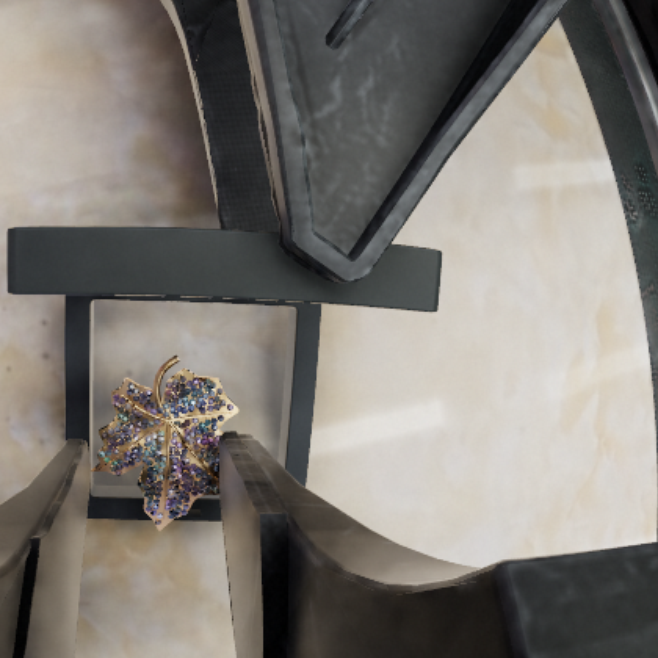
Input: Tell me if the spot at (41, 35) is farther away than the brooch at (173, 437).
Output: yes
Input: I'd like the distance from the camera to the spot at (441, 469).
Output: roughly 20 centimeters
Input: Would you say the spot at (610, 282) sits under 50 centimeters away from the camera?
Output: yes
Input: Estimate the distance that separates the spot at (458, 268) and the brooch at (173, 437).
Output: roughly 11 centimeters
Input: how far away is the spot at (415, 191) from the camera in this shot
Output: roughly 9 centimeters
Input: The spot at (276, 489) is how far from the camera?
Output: roughly 11 centimeters
